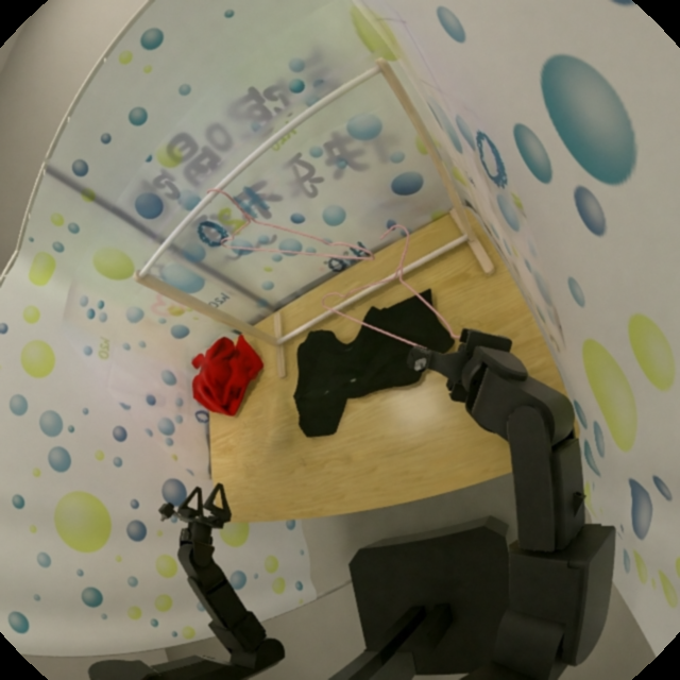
Q1. The red shirt seen at (222, 363) closer than 40 centimeters to the lens?
A. Yes B. No
A1. B.

Q2. The surface at (409, 657) closer than 30 centimeters to the lens?
A. No B. Yes
A2. A.

Q3. The surface at (378, 515) closer than 200 centimeters to the lens?
A. Yes B. No
A3. A.

Q4. The surface at (443, 504) closer than 200 centimeters to the lens?
A. No B. Yes
A4. B.

